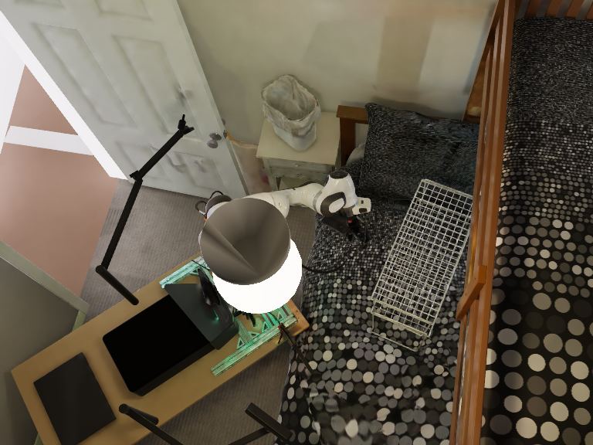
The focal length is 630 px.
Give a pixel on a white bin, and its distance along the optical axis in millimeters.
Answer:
(296, 103), 3067 millimeters

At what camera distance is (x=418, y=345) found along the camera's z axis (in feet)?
8.720

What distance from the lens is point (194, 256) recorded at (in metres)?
2.913

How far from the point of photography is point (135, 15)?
2321 millimetres

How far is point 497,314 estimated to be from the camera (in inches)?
68.95

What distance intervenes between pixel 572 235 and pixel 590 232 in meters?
0.052

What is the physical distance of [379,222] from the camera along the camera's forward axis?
9.385ft

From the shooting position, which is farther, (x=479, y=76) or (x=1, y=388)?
(x=1, y=388)

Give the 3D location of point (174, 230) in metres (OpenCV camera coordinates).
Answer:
(-0.730, 0.049, 3.763)

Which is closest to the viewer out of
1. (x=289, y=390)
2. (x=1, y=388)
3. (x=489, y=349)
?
(x=489, y=349)

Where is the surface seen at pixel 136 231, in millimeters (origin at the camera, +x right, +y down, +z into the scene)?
(-967, 54, 3784)

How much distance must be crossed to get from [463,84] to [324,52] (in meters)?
0.638

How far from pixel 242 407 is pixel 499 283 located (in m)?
1.918

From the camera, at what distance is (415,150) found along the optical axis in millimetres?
2785

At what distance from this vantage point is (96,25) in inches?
95.84

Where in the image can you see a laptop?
(66, 398)

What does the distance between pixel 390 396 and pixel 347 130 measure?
1266mm

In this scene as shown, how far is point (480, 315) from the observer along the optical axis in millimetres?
1646

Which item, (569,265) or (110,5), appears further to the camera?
(110,5)

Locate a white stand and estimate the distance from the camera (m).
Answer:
(427,181), 2.554 m
